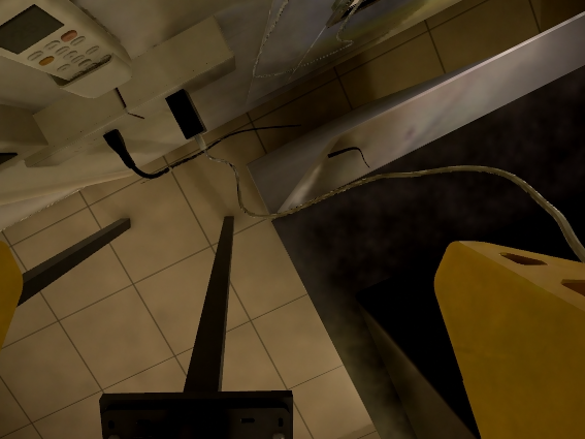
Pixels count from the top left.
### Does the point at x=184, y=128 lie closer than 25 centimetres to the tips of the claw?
no

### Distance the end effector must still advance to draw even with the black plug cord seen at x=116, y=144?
approx. 33.0 centimetres

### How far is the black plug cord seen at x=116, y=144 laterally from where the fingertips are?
13.5 centimetres to the left

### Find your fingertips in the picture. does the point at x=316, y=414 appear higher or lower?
lower

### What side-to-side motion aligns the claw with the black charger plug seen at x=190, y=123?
4.9 centimetres to the left

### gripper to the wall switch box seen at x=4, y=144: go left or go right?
left

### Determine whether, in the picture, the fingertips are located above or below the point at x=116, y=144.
below

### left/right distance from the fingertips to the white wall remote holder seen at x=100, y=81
11.0 centimetres to the left

